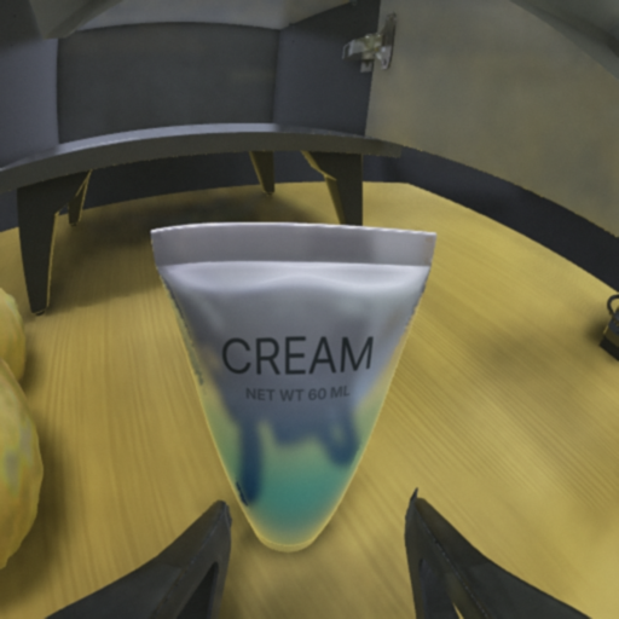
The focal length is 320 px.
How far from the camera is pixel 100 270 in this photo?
0.942 ft

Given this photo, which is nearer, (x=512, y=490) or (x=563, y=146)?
(x=563, y=146)

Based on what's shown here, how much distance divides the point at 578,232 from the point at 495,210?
305 millimetres

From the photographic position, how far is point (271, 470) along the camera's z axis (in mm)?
69

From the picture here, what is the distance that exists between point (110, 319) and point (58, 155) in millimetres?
135

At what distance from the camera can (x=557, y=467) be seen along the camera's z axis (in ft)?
0.454

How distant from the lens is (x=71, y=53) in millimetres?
262

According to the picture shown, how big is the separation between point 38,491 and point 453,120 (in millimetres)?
306

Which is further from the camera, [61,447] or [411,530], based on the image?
[61,447]

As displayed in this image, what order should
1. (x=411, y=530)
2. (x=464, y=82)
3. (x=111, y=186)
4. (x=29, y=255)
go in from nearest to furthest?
(x=411, y=530)
(x=464, y=82)
(x=29, y=255)
(x=111, y=186)

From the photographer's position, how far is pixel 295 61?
0.389 m

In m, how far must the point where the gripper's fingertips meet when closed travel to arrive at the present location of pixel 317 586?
0.050

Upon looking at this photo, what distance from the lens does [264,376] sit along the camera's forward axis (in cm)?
6.1

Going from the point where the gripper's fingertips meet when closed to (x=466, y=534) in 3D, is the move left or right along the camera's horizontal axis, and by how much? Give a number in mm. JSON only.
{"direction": "right", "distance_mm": 72}

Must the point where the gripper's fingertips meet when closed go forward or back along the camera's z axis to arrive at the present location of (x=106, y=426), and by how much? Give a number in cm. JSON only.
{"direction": "forward", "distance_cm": 6.2}

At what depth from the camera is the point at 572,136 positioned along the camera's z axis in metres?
0.094

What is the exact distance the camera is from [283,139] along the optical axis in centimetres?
23.8

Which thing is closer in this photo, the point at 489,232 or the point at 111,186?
the point at 489,232

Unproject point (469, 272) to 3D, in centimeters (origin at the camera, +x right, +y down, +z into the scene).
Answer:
(19.6, -4.5, 35.4)

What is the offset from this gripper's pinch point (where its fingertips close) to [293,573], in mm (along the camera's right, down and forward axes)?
(-10, 45, 16)

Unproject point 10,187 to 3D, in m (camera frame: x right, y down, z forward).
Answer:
(-0.212, -0.086, 0.142)

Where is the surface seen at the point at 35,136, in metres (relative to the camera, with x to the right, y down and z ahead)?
(-0.314, -0.199, 0.229)

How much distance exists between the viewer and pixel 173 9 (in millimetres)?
262

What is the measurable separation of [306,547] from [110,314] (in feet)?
0.734

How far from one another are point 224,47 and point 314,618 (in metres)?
0.634

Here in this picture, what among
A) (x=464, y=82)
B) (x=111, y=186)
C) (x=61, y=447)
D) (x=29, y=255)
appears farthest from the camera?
(x=111, y=186)

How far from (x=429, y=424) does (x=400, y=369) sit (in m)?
0.048
